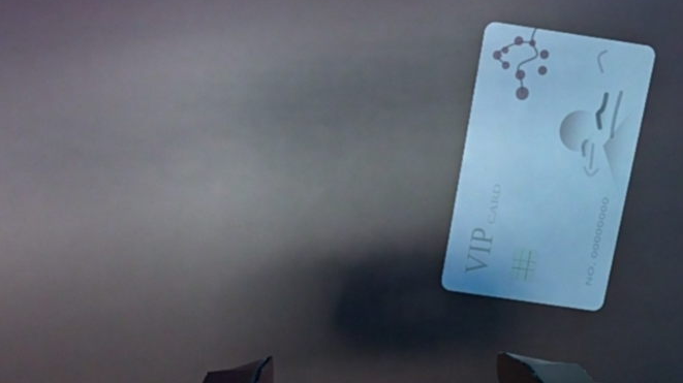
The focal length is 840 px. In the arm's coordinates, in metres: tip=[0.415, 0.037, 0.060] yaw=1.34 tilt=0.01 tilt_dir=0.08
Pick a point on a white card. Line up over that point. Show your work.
White card: pixel (535, 173)
Where the gripper would land: (377, 325)
Gap right in the picture ≈ 0.051 m
Gap up in the picture ≈ 0.049 m
Picture right, in the arm's axes = (cos(yaw), sin(yaw)) = (cos(1.34), sin(1.34)) = (0.229, 0.973)
Picture up, in the arm's axes = (-sin(yaw), cos(yaw)) = (-0.973, 0.229)
Move = gap right * picture right + gap up * picture up = 0.051 * (0.229, 0.973) + 0.049 * (-0.973, 0.229) = (-0.036, 0.061) m
New position = tip + move = (0.415, 0.037) + (-0.036, 0.061) = (0.379, 0.098) m
Length of the move = sqrt((-0.036)^2 + 0.061^2) = 0.071 m
Lined up to begin with (within 0.02 m)? 0.071 >= 0.02, so no
